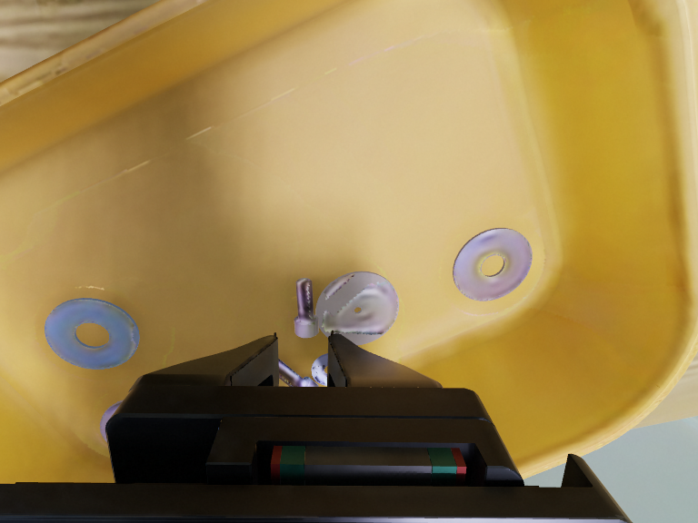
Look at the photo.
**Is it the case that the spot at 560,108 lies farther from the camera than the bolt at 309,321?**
No.

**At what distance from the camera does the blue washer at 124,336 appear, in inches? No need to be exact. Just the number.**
7

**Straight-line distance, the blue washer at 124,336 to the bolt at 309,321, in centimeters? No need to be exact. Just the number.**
7

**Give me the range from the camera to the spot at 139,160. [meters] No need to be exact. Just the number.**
0.14

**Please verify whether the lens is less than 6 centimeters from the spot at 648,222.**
No.

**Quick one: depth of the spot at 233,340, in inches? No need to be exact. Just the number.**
7

